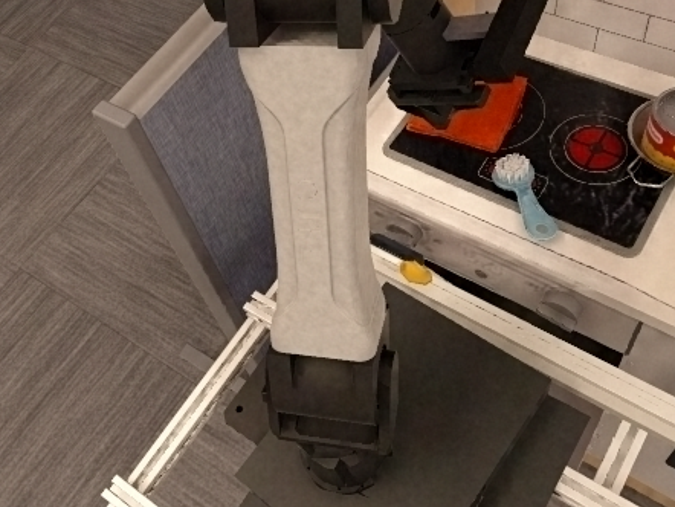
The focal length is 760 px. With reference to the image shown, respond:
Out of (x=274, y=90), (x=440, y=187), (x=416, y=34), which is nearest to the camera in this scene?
(x=274, y=90)

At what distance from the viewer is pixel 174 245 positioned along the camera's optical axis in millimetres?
858

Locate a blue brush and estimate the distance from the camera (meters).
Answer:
(515, 168), 0.757 meters

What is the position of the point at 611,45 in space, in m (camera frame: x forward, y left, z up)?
(0.838, -0.300, 0.229)

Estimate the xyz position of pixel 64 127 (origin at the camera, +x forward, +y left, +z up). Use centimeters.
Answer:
(180.3, 66.3, 30.6)

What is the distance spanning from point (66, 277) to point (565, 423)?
1234 millimetres

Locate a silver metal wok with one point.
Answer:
(636, 121)

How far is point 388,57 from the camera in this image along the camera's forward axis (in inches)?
41.31

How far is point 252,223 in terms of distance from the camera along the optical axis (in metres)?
0.93

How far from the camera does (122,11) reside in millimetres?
1997

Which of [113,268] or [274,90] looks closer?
[274,90]

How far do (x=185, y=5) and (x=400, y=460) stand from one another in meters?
1.68

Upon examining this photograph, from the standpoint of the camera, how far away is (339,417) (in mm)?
488

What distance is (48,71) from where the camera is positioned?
1916 mm

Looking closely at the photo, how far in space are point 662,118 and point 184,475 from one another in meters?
0.98

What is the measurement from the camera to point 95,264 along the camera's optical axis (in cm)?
158.4

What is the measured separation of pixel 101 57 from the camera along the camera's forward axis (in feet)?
6.28

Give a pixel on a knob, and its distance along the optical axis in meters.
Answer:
(559,309), 0.766 meters

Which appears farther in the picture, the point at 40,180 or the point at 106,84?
the point at 106,84

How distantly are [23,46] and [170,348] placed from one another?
3.428 feet
